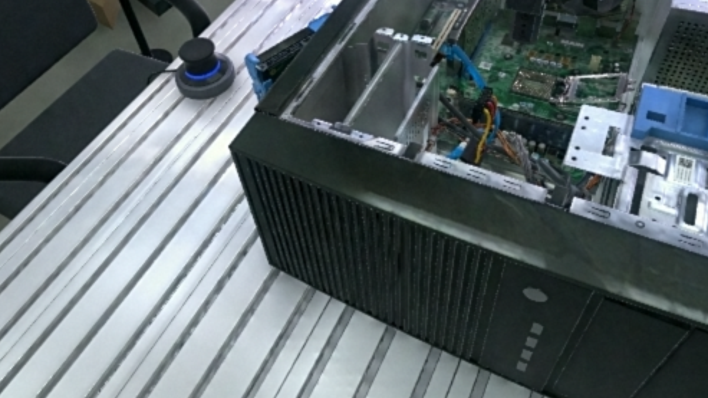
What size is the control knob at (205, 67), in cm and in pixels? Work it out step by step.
True size ≈ 7.8 cm
Edge pixels: (205, 37), (205, 99)
Size in pixels = 99 - 37 = 62 px
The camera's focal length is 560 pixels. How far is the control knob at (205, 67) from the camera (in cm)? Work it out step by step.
Depth = focal length * true size / size in pixels = 560 * 7.8 / 62 = 70.5 cm
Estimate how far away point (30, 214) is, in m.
0.626
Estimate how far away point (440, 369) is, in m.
0.457
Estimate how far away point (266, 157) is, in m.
0.402
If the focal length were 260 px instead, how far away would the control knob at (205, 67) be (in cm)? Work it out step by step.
Depth = focal length * true size / size in pixels = 260 * 7.8 / 62 = 32.7 cm
